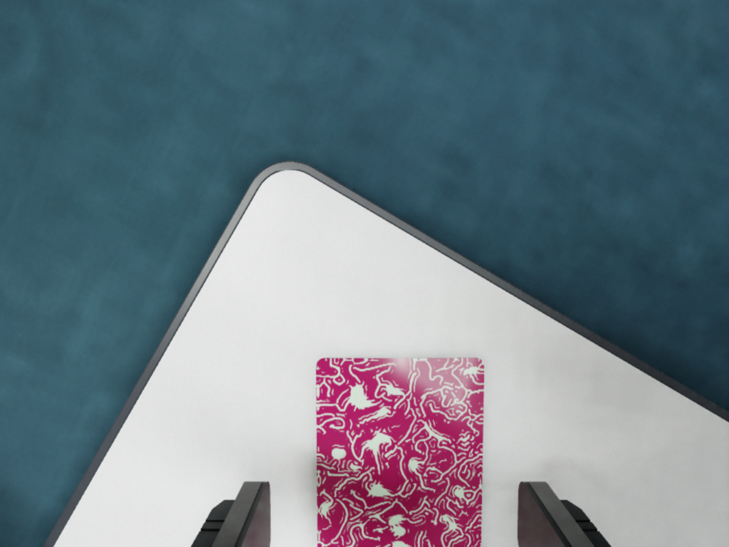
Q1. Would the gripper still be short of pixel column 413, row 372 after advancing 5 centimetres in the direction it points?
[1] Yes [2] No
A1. [2] No

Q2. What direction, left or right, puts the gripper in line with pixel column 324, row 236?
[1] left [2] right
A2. [1] left

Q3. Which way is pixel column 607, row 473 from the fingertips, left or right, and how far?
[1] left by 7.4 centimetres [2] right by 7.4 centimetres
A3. [2] right by 7.4 centimetres

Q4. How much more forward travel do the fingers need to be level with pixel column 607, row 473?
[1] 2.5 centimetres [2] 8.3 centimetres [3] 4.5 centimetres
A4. [1] 2.5 centimetres

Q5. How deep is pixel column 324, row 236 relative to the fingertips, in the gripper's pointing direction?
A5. 2.5 centimetres

